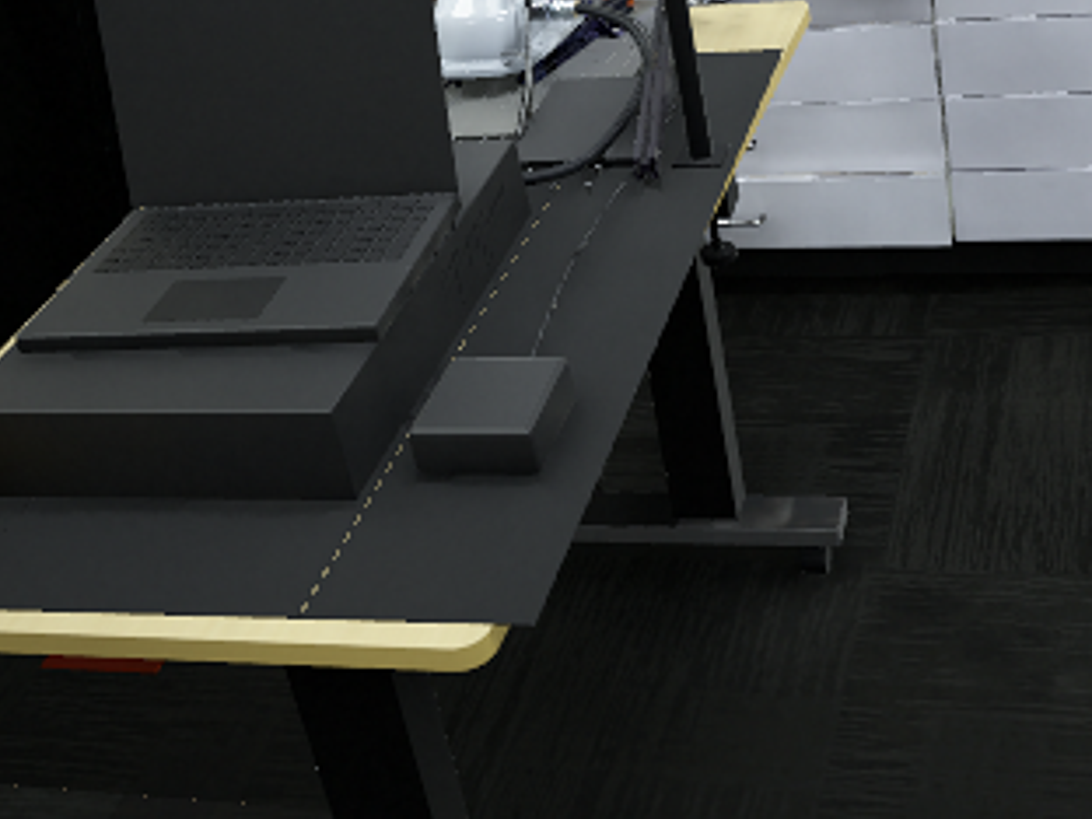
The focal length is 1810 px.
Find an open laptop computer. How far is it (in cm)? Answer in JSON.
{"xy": [271, 75], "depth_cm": 171.2}
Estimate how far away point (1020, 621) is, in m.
2.52
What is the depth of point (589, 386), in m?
1.57
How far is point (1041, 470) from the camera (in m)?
2.81
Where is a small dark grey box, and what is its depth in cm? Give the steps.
Location: (481, 407)
Opposite edges: (420, 416), (566, 416)
Size in pixels = 566 - 420 = 146 px
Actual size ≈ 12.0 cm
Distance = focal length · actual size / size in pixels = 1810 · 12.0 / 146 = 148.8 cm
